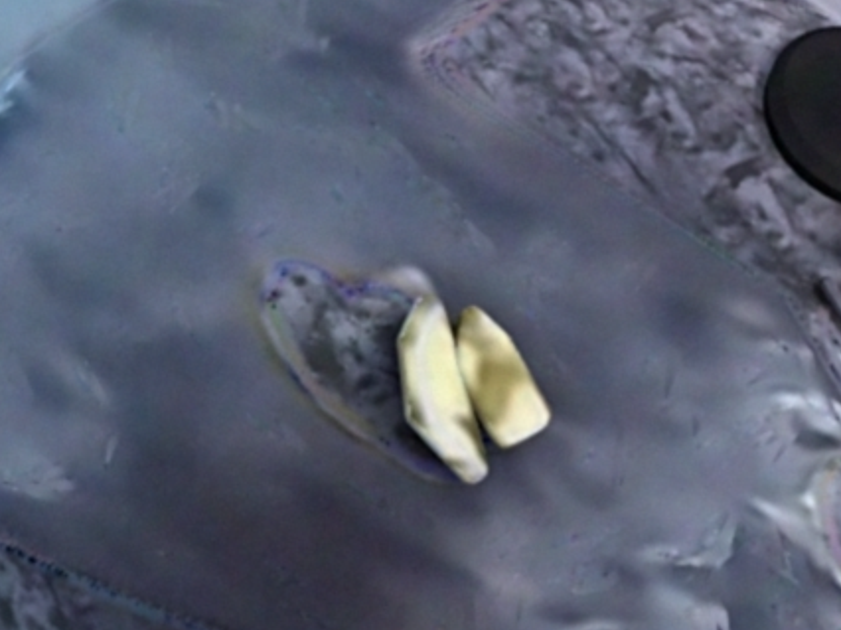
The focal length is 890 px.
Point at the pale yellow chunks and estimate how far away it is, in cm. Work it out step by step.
Location: (431, 382)
Opposite edges: (406, 316), (513, 446)
Span in the image = sqrt((513 - 406)**2 + (446 - 316)**2) = 168 px
True span ~ 4.0 cm
Distance = focal length * true span / span in the image = 890 * 4.0 / 168 = 21.2 cm
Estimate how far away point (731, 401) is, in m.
0.217
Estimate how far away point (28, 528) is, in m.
0.200
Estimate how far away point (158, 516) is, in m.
0.203
